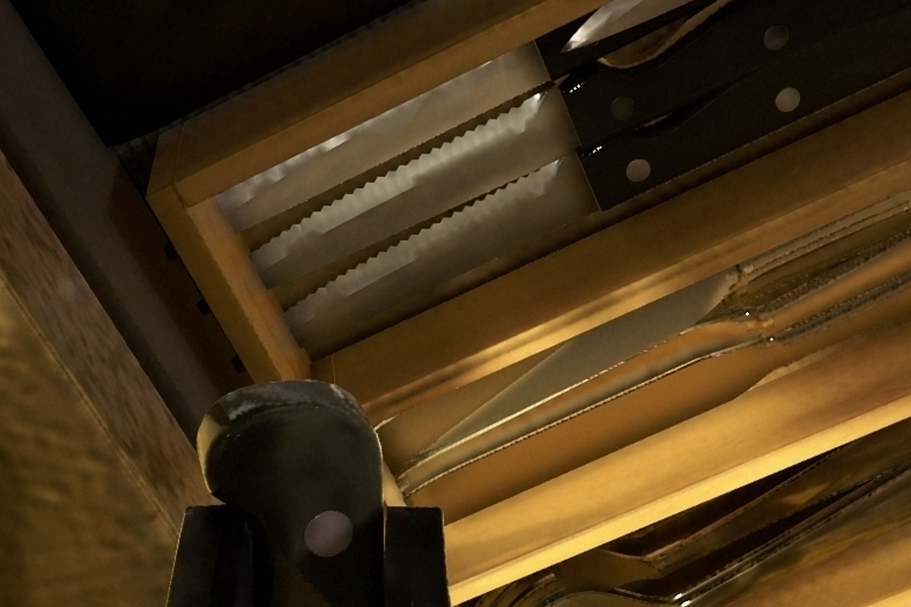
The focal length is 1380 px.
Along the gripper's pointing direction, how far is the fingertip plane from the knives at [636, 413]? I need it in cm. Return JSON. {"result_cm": 18.9}
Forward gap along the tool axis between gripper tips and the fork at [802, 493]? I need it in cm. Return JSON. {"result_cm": 18.6}
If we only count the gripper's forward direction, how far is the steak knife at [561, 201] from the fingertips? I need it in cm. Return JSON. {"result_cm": 19.7}
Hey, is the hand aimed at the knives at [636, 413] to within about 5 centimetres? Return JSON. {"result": false}
